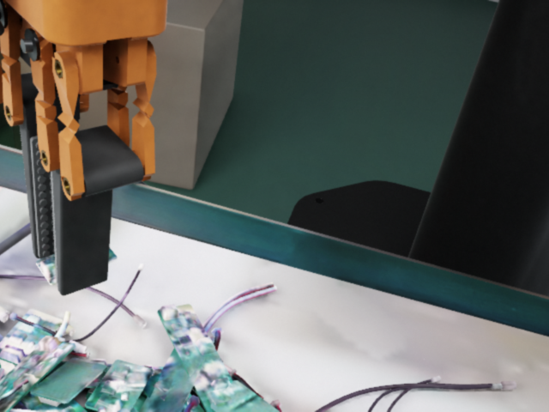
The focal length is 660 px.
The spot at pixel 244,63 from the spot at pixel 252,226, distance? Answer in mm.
1890 mm
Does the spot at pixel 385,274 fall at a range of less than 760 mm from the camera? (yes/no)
yes
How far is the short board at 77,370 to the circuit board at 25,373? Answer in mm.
23 mm
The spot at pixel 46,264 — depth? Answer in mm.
286 mm
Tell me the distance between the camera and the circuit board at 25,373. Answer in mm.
266 mm
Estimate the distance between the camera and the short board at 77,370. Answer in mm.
281 mm
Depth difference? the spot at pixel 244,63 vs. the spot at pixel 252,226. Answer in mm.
1823 mm
